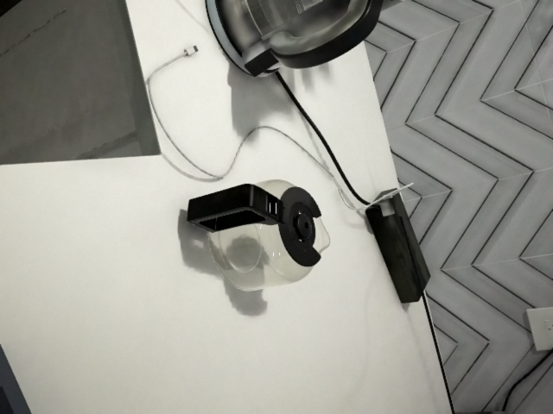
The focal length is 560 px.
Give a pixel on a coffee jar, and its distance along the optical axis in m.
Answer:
[276,248], 0.604 m

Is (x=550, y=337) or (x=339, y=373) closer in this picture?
(x=339, y=373)

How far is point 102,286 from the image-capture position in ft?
1.698

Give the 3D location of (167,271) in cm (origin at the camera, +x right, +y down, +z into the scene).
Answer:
(-11.4, 6.7, 58.5)

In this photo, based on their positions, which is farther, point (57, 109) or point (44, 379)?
point (57, 109)

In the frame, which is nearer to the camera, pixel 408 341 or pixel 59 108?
pixel 59 108

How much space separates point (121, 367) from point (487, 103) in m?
0.806

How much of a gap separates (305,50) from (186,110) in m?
0.157

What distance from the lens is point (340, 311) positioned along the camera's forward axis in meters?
0.849

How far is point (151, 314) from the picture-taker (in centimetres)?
55.7

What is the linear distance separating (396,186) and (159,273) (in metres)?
0.662

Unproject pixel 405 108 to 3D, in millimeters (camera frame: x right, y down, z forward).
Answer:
(256, -196, 1109)

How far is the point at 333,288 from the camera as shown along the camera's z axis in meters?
0.845

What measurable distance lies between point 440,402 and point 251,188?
0.727 m

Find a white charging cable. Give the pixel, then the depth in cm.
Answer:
(187, 53), 67.9 cm

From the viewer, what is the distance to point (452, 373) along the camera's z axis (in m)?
1.114

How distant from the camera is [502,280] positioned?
40.98 inches

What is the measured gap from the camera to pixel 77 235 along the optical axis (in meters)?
0.508

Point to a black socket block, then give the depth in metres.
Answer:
(389, 204), 0.941 metres

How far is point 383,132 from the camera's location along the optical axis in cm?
112.5
